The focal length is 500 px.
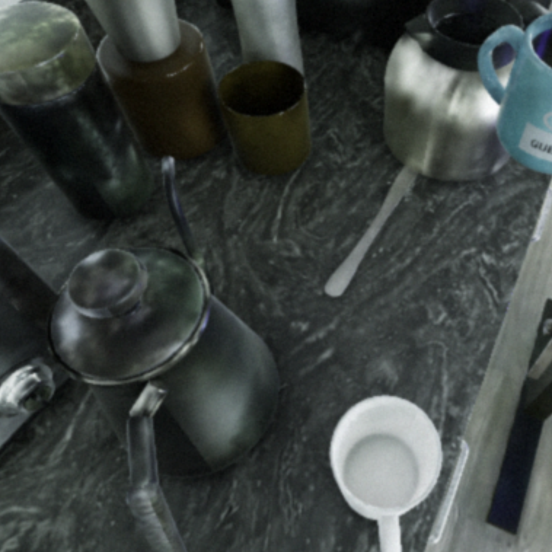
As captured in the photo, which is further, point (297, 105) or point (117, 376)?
point (297, 105)

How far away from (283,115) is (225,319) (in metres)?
0.242

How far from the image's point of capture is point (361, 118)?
1.984 ft

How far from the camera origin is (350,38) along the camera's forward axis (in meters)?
0.685

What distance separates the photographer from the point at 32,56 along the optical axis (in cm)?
41.3

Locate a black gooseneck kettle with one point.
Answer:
(204, 412)

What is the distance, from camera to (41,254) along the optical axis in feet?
1.834

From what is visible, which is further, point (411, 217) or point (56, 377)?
point (411, 217)

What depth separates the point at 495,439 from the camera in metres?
1.205

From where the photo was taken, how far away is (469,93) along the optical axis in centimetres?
44.3

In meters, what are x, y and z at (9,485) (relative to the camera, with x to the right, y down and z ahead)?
(-0.196, 0.160, 0.444)

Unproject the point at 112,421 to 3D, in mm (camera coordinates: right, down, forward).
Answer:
(-104, 97, 372)

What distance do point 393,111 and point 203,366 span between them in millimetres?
340

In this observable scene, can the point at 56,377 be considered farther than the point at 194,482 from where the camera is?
Yes

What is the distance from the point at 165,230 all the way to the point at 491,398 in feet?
3.444

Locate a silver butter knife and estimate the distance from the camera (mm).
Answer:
(398,188), 538 mm

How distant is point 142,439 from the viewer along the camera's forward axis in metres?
0.294

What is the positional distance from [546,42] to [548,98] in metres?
0.065

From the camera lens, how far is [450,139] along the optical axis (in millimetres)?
479
